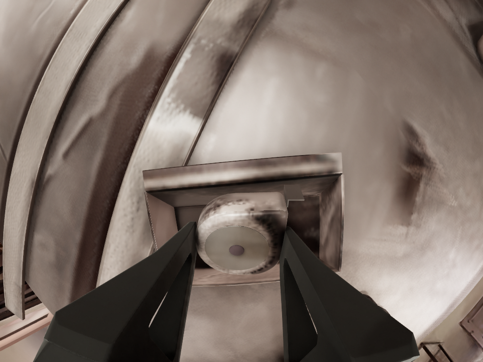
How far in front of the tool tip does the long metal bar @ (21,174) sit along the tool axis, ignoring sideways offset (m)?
About 0.036 meters.
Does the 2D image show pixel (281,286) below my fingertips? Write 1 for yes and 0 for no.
1.
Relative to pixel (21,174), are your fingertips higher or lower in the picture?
Lower.
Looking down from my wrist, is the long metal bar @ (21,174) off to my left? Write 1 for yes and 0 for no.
1
